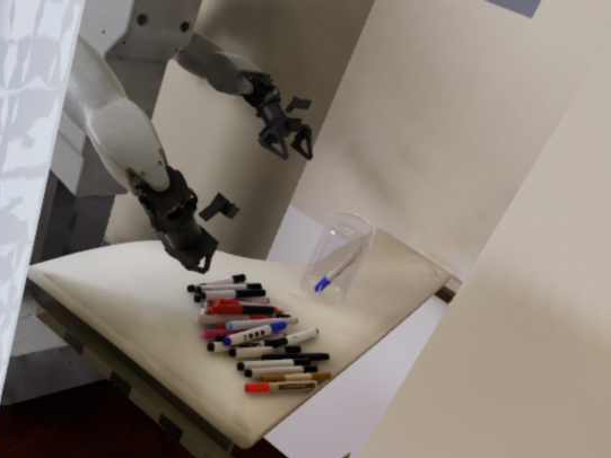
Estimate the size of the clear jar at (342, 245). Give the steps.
Physical size ≈ 19.5 cm
Opposite edges: (315, 301), (358, 215)
Apparent size = √((358 − 315)² + (301 − 215)²) = 96 px
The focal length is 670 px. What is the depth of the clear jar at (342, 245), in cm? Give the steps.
Depth = focal length × physical size / apparent size = 670 × 19.5 / 96 = 136.1 cm
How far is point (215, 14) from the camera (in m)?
1.954
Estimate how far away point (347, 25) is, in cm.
174.3
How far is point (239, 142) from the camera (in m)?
2.017
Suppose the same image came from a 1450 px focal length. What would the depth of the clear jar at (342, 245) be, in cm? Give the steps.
Depth = focal length × physical size / apparent size = 1450 × 19.5 / 96 = 294.5 cm
